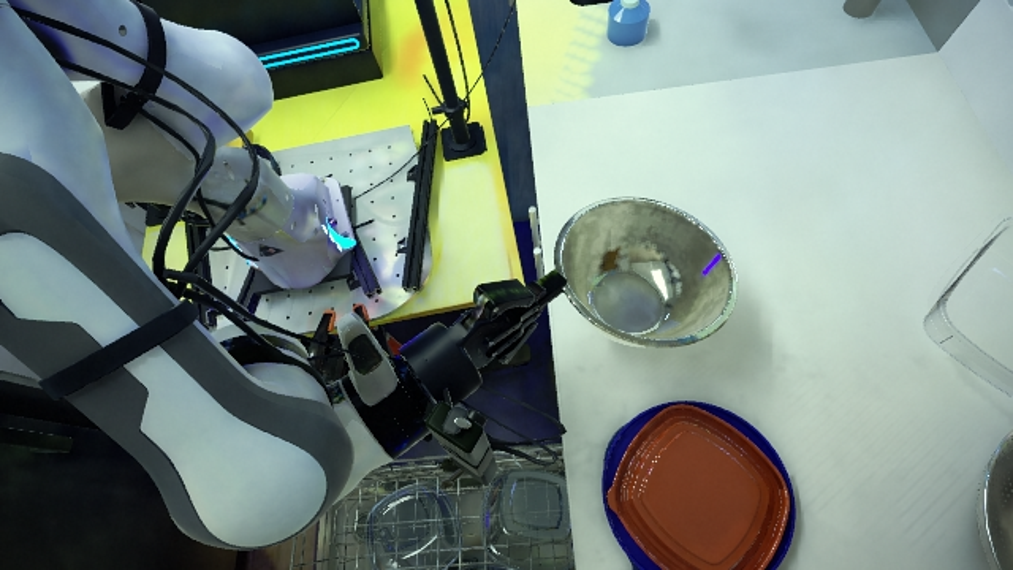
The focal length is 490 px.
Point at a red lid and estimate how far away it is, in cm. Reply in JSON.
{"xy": [705, 477], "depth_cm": 51.1}
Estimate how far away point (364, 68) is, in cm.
103.3
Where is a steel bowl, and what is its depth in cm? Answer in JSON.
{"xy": [657, 271], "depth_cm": 59.6}
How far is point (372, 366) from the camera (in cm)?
40.5
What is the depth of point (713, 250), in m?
0.54
